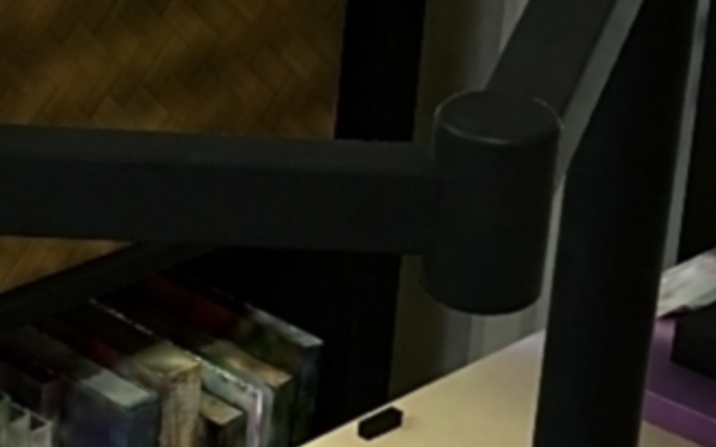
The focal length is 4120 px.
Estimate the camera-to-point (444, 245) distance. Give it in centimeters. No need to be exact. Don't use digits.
One hundred three centimetres
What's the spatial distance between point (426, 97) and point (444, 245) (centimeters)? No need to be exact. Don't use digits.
One hundred eighty-two centimetres
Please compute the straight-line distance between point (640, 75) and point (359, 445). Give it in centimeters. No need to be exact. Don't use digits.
Twenty-nine centimetres
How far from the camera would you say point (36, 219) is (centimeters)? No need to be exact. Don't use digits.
One hundred three centimetres
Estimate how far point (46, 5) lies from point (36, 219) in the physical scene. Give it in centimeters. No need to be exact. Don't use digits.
One hundred nine centimetres
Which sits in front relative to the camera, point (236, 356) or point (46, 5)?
Point (46, 5)
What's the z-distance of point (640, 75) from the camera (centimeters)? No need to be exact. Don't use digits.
One hundred twenty-nine centimetres
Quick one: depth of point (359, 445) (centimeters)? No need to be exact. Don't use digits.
One hundred fifty-three centimetres
